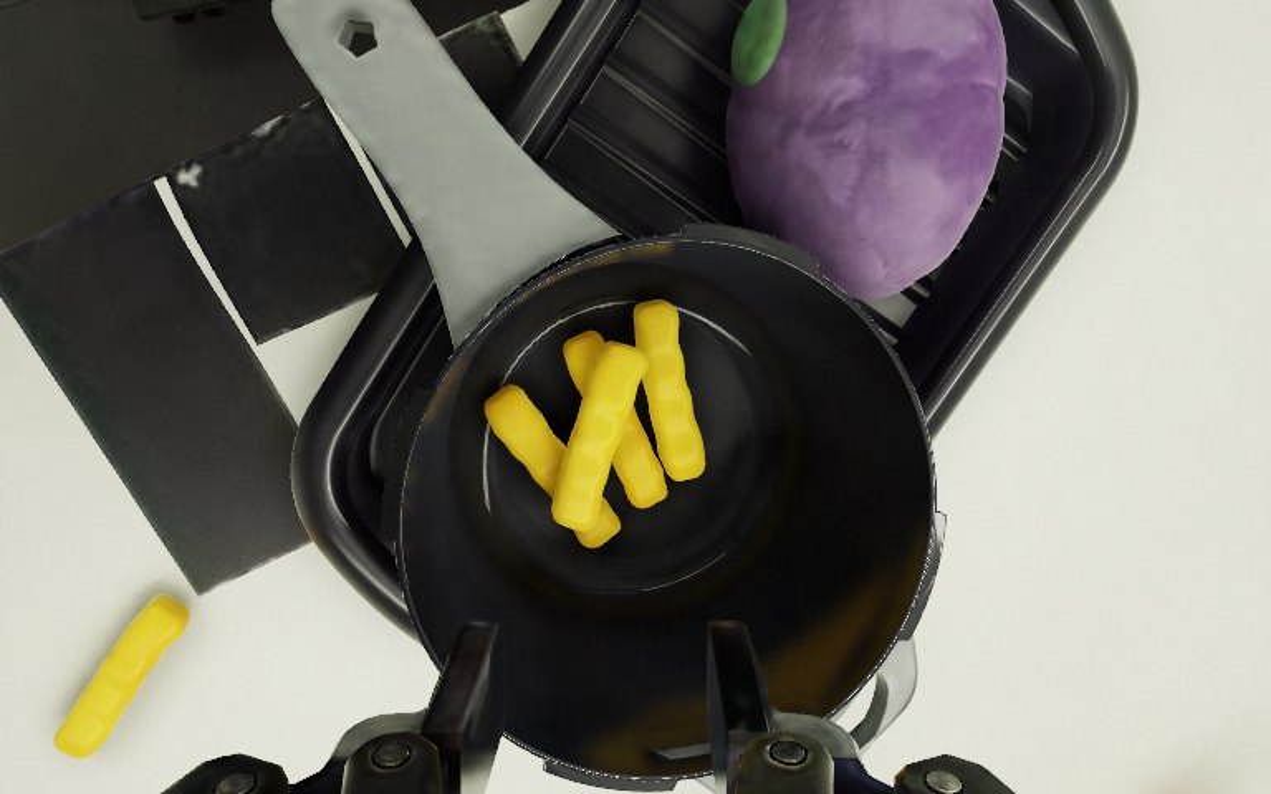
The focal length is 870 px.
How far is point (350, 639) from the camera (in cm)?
26.7
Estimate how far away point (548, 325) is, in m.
0.250
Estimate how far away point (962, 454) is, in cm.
28.7
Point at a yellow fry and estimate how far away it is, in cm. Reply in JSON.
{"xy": [661, 318], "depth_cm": 24.1}
